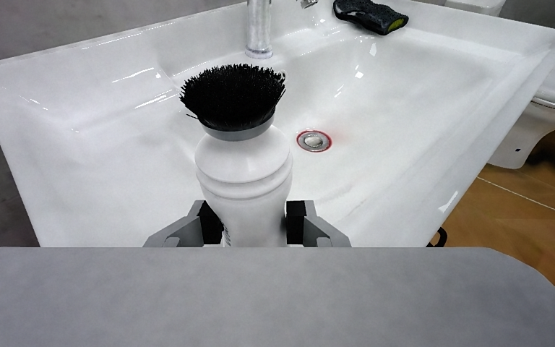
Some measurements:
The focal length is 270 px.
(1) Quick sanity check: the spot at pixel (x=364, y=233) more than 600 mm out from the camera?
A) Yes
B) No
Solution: B)
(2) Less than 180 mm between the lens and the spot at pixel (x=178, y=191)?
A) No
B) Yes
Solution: A)
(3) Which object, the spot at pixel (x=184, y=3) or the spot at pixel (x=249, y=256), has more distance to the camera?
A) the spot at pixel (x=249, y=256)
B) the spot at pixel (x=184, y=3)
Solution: B)
